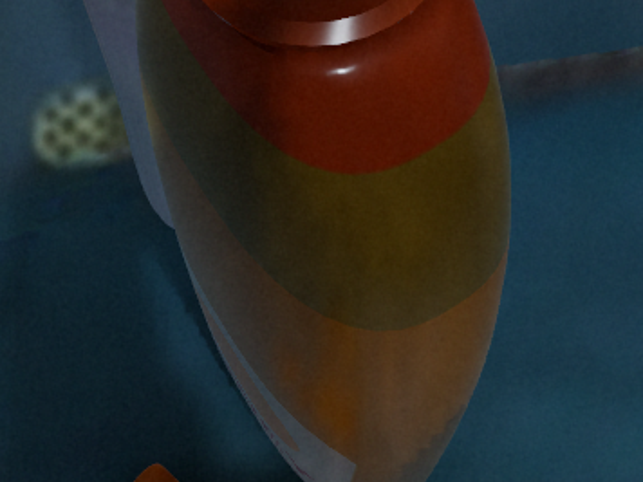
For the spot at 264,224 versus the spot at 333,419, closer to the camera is the spot at 264,224.
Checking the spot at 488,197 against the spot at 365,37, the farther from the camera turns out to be the spot at 488,197.
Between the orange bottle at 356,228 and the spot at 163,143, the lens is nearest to the orange bottle at 356,228.
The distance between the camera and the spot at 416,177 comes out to 11 centimeters.
